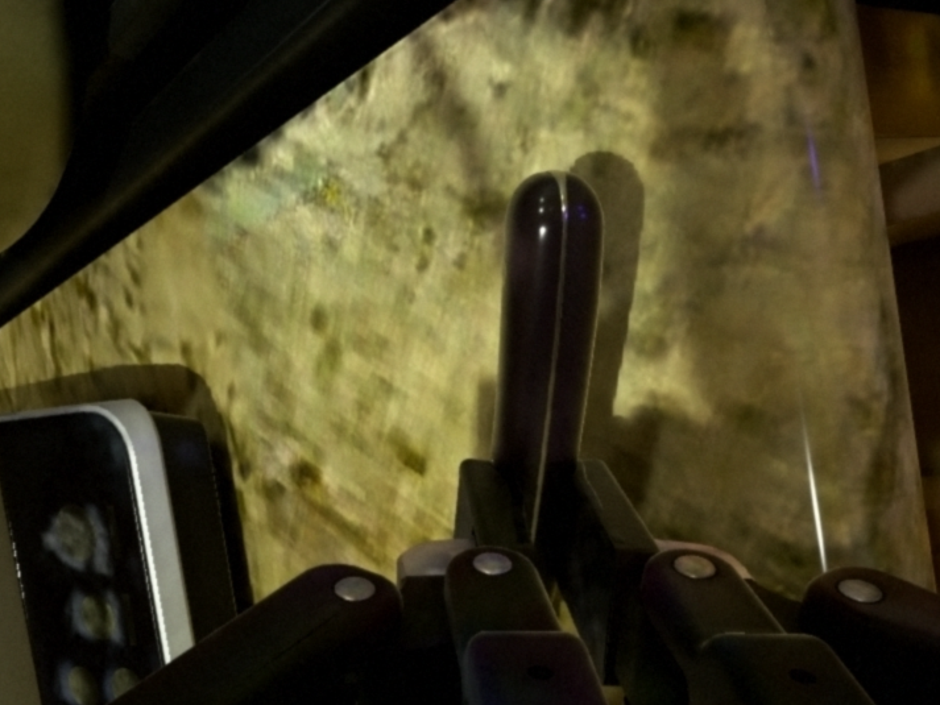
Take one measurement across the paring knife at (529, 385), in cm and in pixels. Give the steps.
True size ≈ 1.4 cm
Edges: (497, 383), (587, 389)
Apparent size = sqrt((587 - 497)^2 + (389 - 383)^2) = 90 px
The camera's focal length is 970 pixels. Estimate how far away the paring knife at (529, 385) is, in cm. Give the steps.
Distance = focal length * true size / apparent size = 970 * 1.4 / 90 = 15.1 cm
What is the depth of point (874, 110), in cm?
23.1
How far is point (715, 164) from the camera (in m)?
0.151
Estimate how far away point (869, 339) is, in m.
0.147
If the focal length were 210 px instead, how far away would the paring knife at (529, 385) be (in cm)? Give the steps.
Distance = focal length * true size / apparent size = 210 * 1.4 / 90 = 3.3 cm
